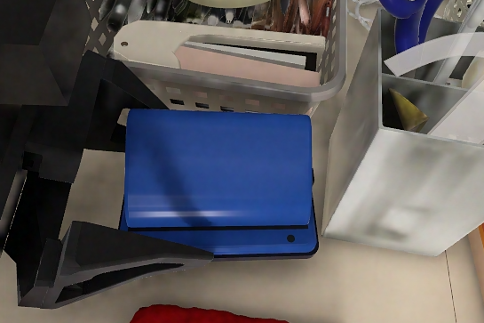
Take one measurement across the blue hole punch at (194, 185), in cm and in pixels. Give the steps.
Actual span ~ 10.4 cm
Opposite edges: (124, 183), (312, 189)
Span in the image = sqrt((312 - 124)**2 + (189 - 183)**2) = 188 px
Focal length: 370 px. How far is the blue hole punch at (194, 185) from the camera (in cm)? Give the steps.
Depth = focal length * actual span / span in the image = 370 * 10.4 / 188 = 20.5 cm
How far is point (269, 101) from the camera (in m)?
0.263
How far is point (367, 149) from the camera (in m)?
0.177
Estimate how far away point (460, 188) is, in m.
0.192
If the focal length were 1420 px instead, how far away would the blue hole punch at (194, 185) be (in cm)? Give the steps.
Depth = focal length * actual span / span in the image = 1420 * 10.4 / 188 = 78.6 cm
